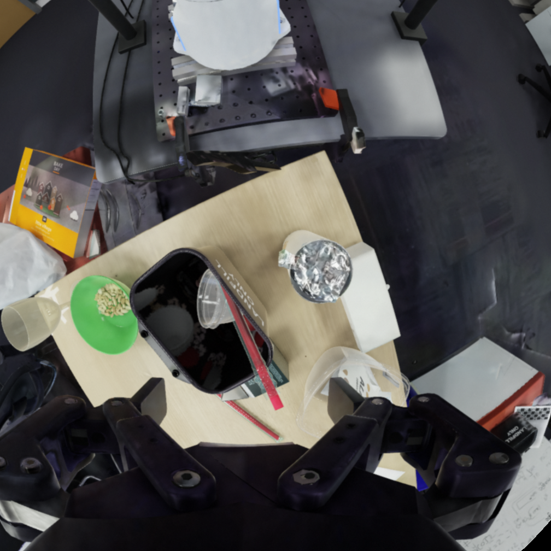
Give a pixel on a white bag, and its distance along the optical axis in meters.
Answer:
(2,265), 0.477 meters

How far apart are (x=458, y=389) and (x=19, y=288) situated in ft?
5.837

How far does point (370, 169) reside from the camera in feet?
3.783

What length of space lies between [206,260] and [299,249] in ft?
0.359

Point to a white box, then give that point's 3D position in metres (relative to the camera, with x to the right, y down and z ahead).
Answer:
(359, 304), at (0.139, 0.049, 0.440)

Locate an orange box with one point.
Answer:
(53, 204)

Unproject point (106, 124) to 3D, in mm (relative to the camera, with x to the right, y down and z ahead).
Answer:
(-309, -281, 390)

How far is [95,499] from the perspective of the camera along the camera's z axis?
1.45 inches

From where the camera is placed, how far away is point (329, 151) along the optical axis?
1.633ft

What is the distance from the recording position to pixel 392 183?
3.829 feet

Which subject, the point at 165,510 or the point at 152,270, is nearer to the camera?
the point at 165,510

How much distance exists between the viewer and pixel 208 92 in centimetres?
36.1

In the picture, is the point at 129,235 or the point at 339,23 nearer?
the point at 339,23

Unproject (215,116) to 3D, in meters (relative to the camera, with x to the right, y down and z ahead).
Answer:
(-0.092, -0.257, 0.386)

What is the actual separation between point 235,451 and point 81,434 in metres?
0.060

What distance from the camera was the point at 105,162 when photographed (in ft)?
1.331

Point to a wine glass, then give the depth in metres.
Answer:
(35, 324), 0.309 metres

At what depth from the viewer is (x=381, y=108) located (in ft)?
1.302

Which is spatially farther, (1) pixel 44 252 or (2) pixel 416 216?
(2) pixel 416 216

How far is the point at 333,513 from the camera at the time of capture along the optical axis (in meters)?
0.042

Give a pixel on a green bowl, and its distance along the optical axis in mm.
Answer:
(101,332), 477 mm

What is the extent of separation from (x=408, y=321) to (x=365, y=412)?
4.576ft
